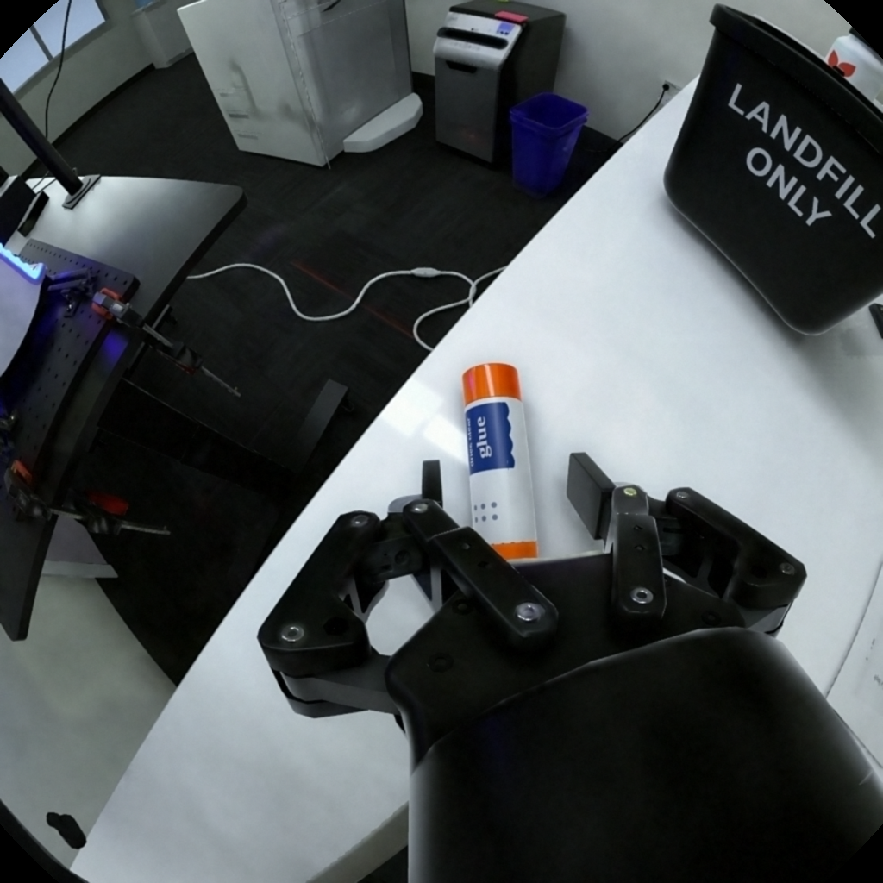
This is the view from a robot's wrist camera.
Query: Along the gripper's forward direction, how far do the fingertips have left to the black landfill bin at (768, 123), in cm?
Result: 0.9
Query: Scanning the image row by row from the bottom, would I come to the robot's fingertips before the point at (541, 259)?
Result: yes
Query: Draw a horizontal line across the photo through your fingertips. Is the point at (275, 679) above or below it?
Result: below
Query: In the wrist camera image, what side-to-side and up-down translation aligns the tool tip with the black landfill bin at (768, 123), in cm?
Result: right: 15.4; up: 19.7
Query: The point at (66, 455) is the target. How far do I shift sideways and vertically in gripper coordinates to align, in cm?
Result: left: 39.9; down: 3.8
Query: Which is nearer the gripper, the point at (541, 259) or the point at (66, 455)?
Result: point at (541, 259)
